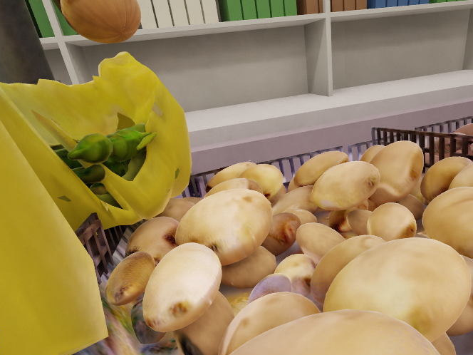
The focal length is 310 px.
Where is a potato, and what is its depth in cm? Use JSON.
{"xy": [205, 224], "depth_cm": 29.3}
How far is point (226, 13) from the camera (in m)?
1.684
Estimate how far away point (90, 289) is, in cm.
19.3
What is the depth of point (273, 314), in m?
0.193
